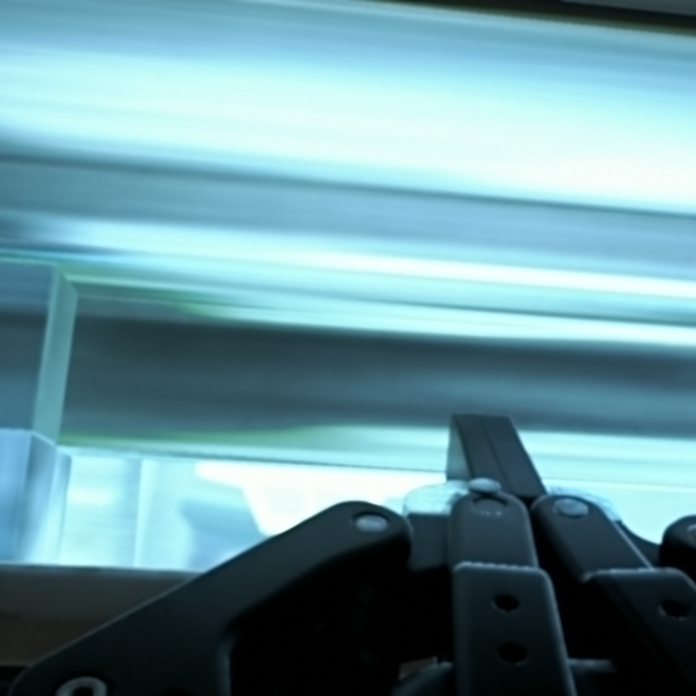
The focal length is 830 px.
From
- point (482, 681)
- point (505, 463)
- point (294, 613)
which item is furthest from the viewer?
point (505, 463)

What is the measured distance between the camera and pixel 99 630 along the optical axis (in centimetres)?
9.3

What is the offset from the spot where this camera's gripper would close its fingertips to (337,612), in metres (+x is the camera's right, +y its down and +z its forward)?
(-0.028, 0.016, -0.049)

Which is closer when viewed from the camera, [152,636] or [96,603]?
[152,636]

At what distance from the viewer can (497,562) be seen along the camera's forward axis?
10.9 centimetres

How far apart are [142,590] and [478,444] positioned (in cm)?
7.0

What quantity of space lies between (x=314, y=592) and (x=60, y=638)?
0.241 ft

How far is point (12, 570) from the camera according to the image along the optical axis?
15.6cm

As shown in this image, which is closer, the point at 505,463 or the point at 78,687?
the point at 78,687

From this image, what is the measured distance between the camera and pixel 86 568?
0.519 feet

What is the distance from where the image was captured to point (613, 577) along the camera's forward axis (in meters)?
0.10

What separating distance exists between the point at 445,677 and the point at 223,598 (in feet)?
0.09

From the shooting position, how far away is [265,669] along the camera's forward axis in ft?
0.34

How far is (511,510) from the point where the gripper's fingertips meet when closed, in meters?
0.05

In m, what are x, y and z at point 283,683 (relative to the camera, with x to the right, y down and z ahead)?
(-0.008, 0.042, 0.104)

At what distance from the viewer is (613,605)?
0.318 feet

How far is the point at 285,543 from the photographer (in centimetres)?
11.1

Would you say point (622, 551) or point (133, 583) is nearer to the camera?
point (622, 551)

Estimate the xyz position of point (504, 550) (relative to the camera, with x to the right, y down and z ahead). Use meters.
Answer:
(0.021, 0.028, 0.112)

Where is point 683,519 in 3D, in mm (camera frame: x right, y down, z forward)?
(50, 26, 124)

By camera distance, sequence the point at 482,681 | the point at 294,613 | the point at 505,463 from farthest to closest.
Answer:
the point at 505,463 → the point at 294,613 → the point at 482,681

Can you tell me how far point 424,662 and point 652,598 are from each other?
0.240 ft

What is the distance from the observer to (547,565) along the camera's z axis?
11.7 centimetres

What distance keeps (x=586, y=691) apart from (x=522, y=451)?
0.201ft
